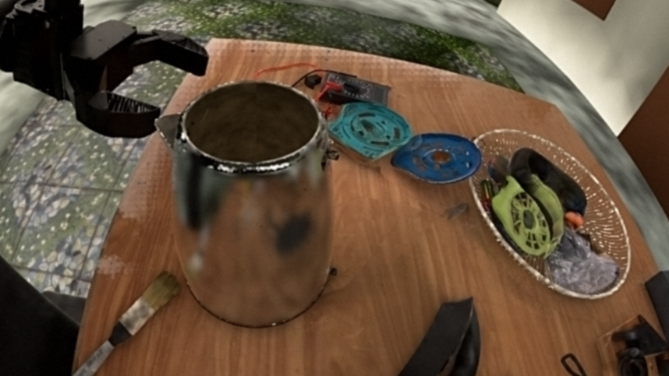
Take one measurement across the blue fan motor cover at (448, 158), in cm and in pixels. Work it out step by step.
Actual span ~ 13.3 cm
Edges: (391, 158), (481, 158)
Span in pixels = 481 - 391 = 90 px
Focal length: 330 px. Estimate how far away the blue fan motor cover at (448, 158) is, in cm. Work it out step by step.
Depth = focal length * actual span / span in pixels = 330 * 13.3 / 90 = 48.8 cm
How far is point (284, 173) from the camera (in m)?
0.183
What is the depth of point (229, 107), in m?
0.243
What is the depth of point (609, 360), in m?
0.330
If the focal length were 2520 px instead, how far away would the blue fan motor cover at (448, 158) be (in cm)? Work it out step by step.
Depth = focal length * actual span / span in pixels = 2520 * 13.3 / 90 = 372.4 cm
